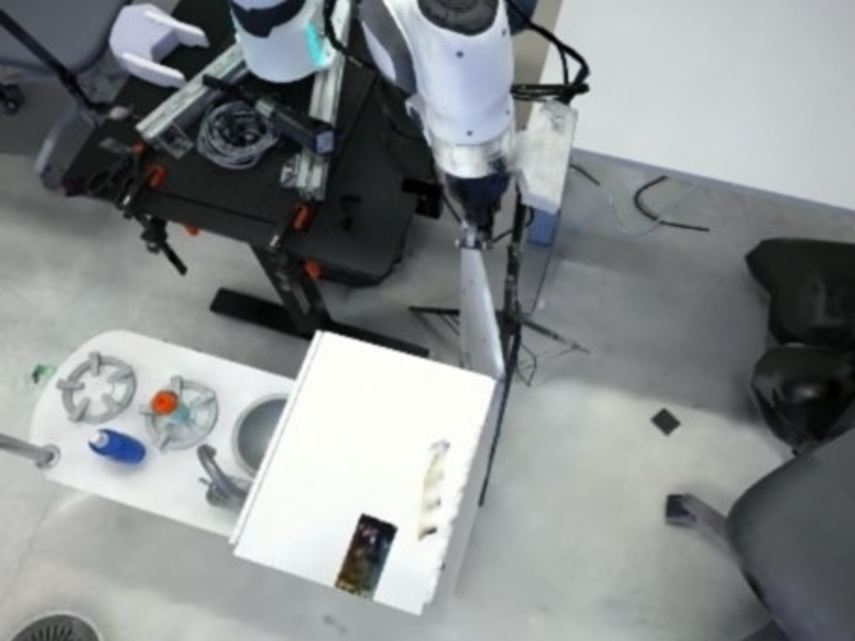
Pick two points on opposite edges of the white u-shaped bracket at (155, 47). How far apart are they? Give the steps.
Physical size ~ 12.8 cm
Opposite edges: (140, 76), (171, 17)
Size in pixels = sqrt((171 - 140)**2 + (76 - 17)**2) = 67 px
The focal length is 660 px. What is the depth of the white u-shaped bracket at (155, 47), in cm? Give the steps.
Depth = focal length * physical size / size in pixels = 660 * 12.8 / 67 = 126.1 cm
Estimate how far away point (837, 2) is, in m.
1.287
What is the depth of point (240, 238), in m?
1.113
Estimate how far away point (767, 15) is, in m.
1.269
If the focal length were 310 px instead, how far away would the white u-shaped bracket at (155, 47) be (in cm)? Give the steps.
Depth = focal length * physical size / size in pixels = 310 * 12.8 / 67 = 59.2 cm
